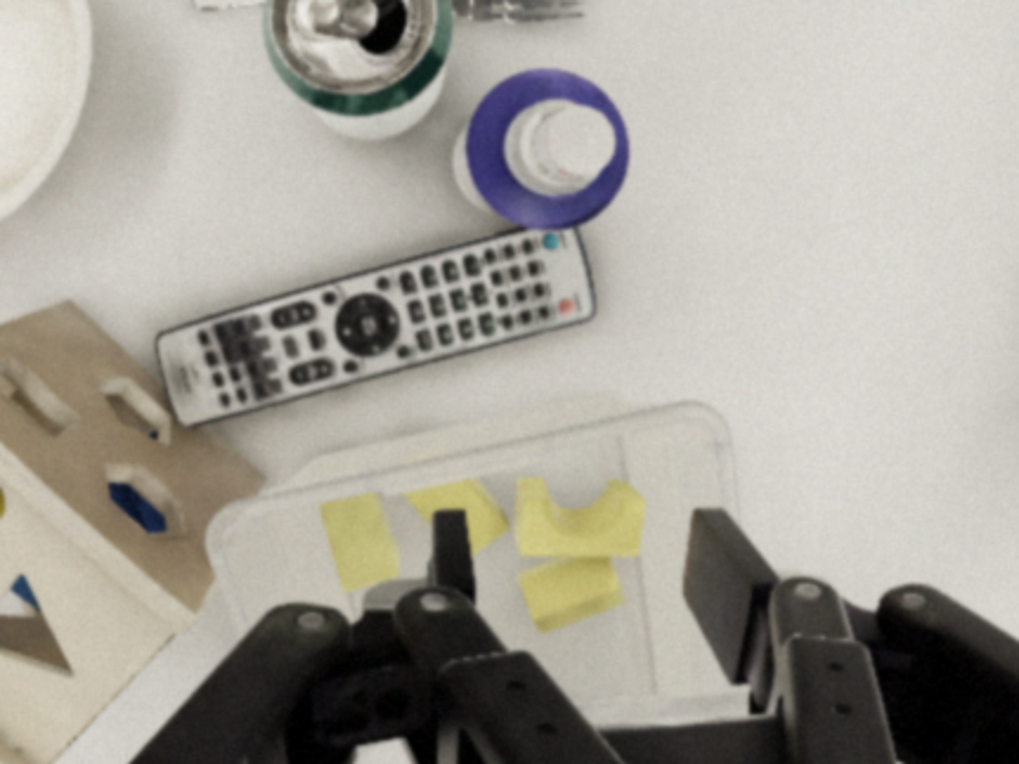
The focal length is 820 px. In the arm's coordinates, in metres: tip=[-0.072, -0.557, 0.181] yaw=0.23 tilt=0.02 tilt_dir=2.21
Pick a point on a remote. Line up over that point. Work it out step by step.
Remote: at (242, 365)
Going straight down, the gripper lands at: (494, 339)
Error right in the picture ≈ -0.118 m
Error up in the picture ≈ -0.009 m
Picture right, in the arm's axes = (cos(yaw), sin(yaw)) = (cos(0.23), sin(0.23)) = (0.974, 0.228)
Picture up, in the arm's axes = (-sin(yaw), cos(yaw)) = (-0.228, 0.974)
Move = error right × picture right + error up × picture up = -0.118 × (0.974, 0.228) + (-0.009) × (-0.228, 0.974) = (-0.113, -0.036) m
Target = tip + move = (-0.072, -0.557) + (-0.113, -0.036) = (-0.185, -0.593) m
Distance to move = √((-0.113)² + (-0.036)²) = 0.119 m
Lined up to begin with (within 0.02 m)? 0.119 ≥ 0.02, so no
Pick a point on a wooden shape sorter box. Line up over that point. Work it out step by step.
Wooden shape sorter box: at (41, 393)
Going straight down, the gripper lands at: (494, 339)
Error right in the picture ≈ -0.189 m
Error up in the picture ≈ -0.006 m
Picture right, in the arm's axes = (cos(yaw), sin(yaw)) = (cos(0.23), sin(0.23)) = (0.974, 0.228)
Picture up, in the arm's axes = (-sin(yaw), cos(yaw)) = (-0.228, 0.974)
Move = error right × picture right + error up × picture up = -0.189 × (0.974, 0.228) + (-0.006) × (-0.228, 0.974) = (-0.183, -0.049) m
Target = tip + move = (-0.072, -0.557) + (-0.183, -0.049) = (-0.255, -0.606) m
Distance to move = √((-0.183)² + (-0.049)²) = 0.189 m
Lined up to begin with (within 0.02 m)? 0.189 ≥ 0.02, so no
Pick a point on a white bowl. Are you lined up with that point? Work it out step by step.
White bowl: at (3, 83)
Going straight down, the gripper lands at: (494, 339)
Error right in the picture ≈ -0.245 m
Error up in the picture ≈ 0.133 m
Picture right, in the arm's axes = (cos(yaw), sin(yaw)) = (cos(0.23), sin(0.23)) = (0.974, 0.228)
Picture up, in the arm's axes = (-sin(yaw), cos(yaw)) = (-0.228, 0.974)
Move = error right × picture right + error up × picture up = -0.245 × (0.974, 0.228) + 0.133 × (-0.228, 0.974) = (-0.269, 0.074) m
Target = tip + move = (-0.072, -0.557) + (-0.269, 0.074) = (-0.341, -0.483) m
Distance to move = √((-0.269)² + 0.074²) = 0.279 m
Lined up (within 0.02 m)? 0.279 ≥ 0.02, so no
